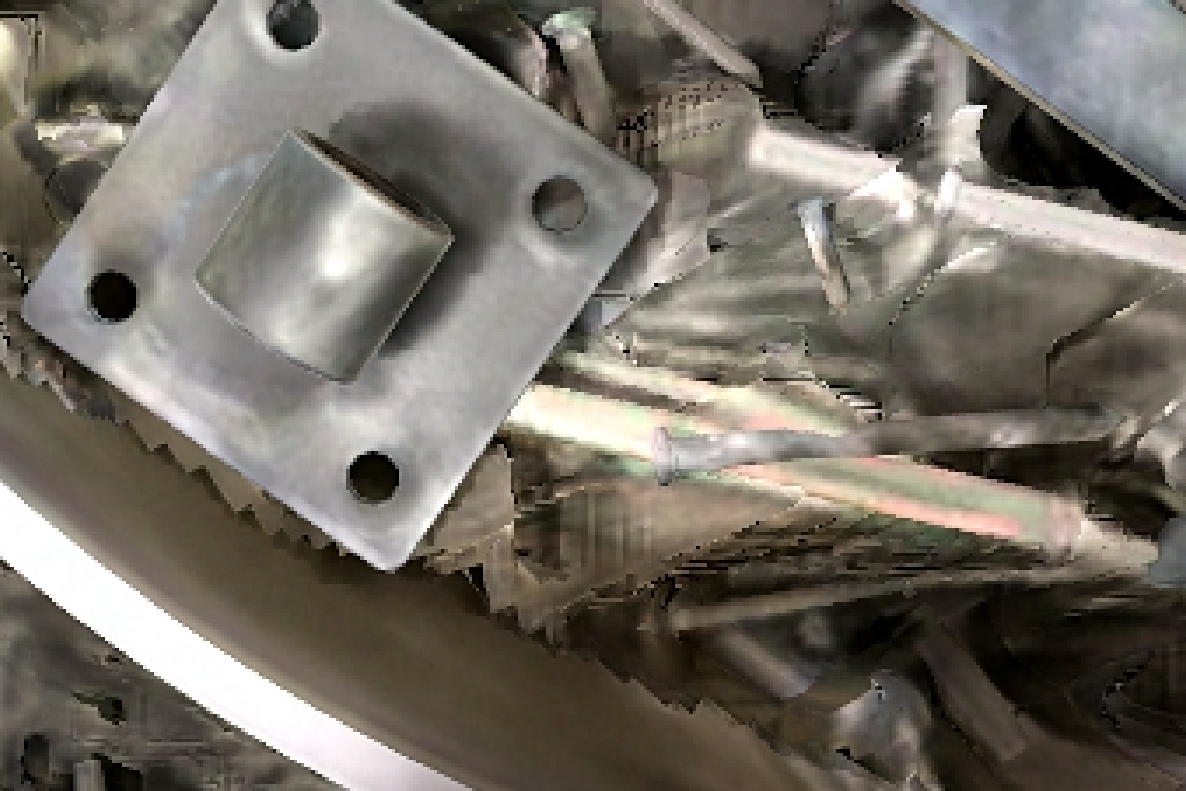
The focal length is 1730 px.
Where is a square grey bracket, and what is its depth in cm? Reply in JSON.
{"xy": [365, 306], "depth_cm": 11.8}
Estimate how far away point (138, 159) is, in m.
0.131
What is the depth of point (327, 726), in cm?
12.7
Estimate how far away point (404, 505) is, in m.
0.131
